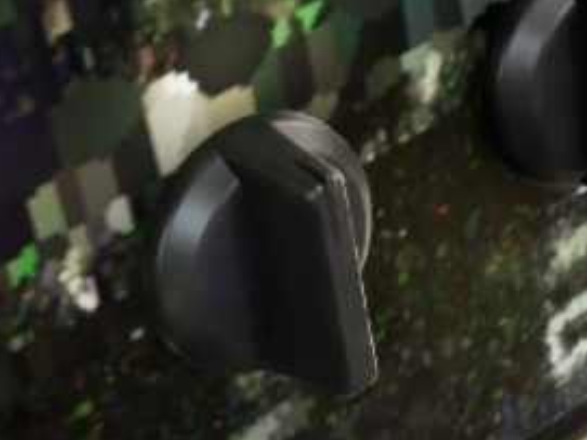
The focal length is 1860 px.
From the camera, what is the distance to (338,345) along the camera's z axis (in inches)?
11.35

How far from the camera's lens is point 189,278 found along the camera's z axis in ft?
0.94

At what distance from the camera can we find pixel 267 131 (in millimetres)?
288

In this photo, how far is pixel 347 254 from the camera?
0.927ft

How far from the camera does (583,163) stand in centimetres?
33.5

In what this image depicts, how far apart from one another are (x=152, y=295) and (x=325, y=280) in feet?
0.09

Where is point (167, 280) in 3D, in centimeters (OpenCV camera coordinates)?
(-1.9, 0.9, 28.7)

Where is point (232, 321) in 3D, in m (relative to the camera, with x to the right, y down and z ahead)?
(-0.010, 0.016, 0.294)

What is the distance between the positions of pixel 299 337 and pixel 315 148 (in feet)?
0.10

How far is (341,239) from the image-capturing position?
0.920 ft

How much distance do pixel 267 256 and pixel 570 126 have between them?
0.07m

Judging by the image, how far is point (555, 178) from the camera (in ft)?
1.10

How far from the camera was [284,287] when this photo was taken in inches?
11.48

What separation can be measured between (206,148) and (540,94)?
0.07 meters

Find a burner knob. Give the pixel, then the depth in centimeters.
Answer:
(239, 220), 28.8 centimeters
